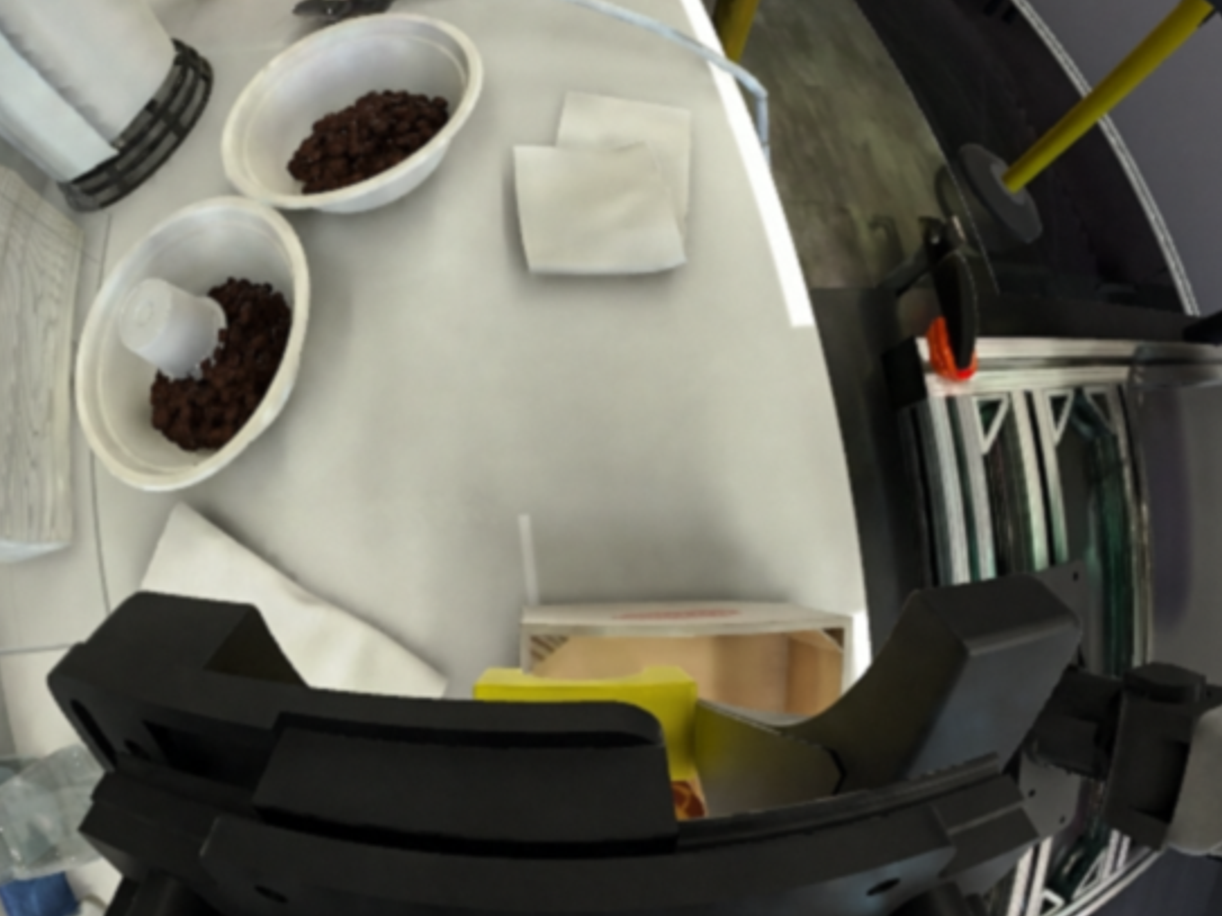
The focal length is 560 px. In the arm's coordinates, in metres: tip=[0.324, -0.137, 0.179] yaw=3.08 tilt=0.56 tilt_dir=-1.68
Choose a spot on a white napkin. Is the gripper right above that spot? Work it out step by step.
White napkin: at (592, 174)
Where the gripper would land: (575, 651)
Error right in the picture ≈ 0.015 m
Error up in the picture ≈ 0.250 m
Picture right, in the arm's axes = (cos(yaw), sin(yaw)) = (cos(3.08), sin(3.08)) = (-0.998, 0.062)
Picture up, in the arm's axes = (-sin(yaw), cos(yaw)) = (-0.062, -0.998)
Move = error right × picture right + error up × picture up = 0.015 × (-0.998, 0.062) + 0.250 × (-0.062, -0.998) = (-0.030, -0.249) m
Goal = tip + move = (0.324, -0.137) + (-0.030, -0.249) = (0.294, -0.386) m
Distance to move = √((-0.030)² + (-0.249)²) = 0.251 m
Lined up (within 0.02 m)? 0.251 ≥ 0.02, so no
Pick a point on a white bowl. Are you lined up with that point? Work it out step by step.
White bowl: at (340, 59)
Where the gripper would land: (575, 651)
Error right in the picture ≈ -0.144 m
Error up in the picture ≈ 0.344 m
Picture right, in the arm's axes = (cos(yaw), sin(yaw)) = (cos(3.08), sin(3.08)) = (-0.998, 0.062)
Picture up, in the arm's axes = (-sin(yaw), cos(yaw)) = (-0.062, -0.998)
Move = error right × picture right + error up × picture up = -0.144 × (-0.998, 0.062) + 0.344 × (-0.062, -0.998) = (0.122, -0.352) m
Goal = tip + move = (0.324, -0.137) + (0.122, -0.352) = (0.446, -0.489) m
Distance to move = √(0.122² + (-0.352)²) = 0.373 m
Lined up (within 0.02 m)? 0.373 ≥ 0.02, so no
